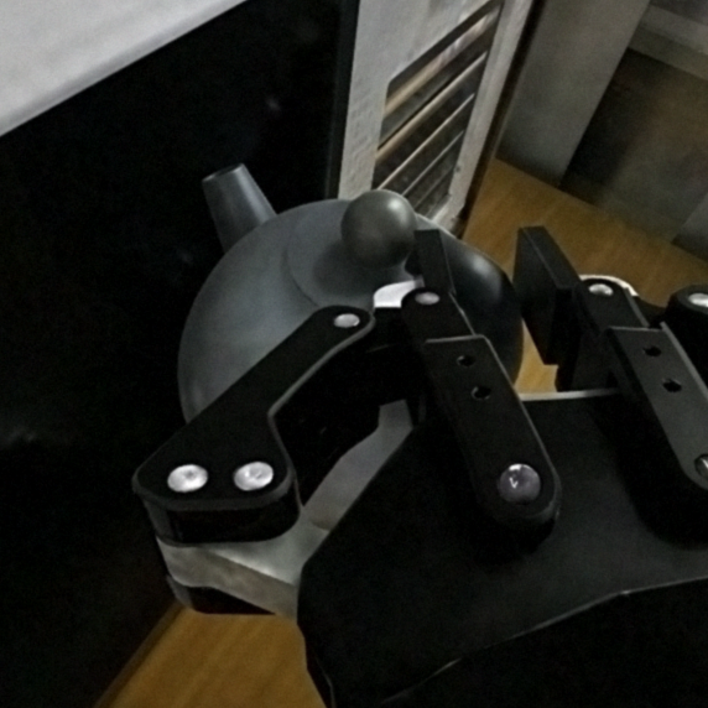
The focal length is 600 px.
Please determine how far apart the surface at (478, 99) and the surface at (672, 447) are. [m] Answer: The distance is about 0.477 m.
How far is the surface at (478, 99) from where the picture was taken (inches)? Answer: The depth is 19.5 in.
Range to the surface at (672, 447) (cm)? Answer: It's 7.8 cm away.
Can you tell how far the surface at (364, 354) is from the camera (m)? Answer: Close to 0.120 m.
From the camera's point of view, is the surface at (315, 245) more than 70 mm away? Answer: yes
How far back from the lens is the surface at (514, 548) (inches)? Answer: Roughly 2.8 in from the viewpoint.
